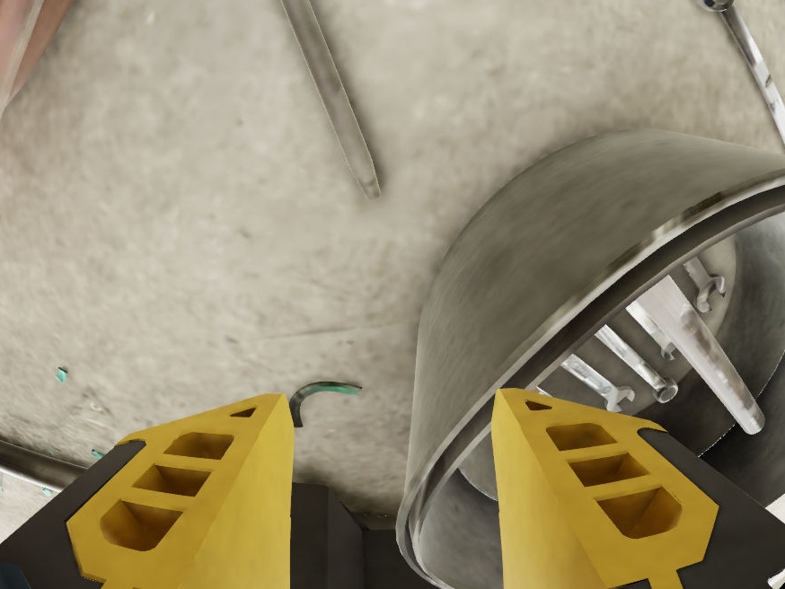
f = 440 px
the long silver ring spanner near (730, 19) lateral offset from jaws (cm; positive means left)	-22.1
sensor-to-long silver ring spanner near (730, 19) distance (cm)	20.5
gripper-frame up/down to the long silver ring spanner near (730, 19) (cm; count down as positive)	-11.7
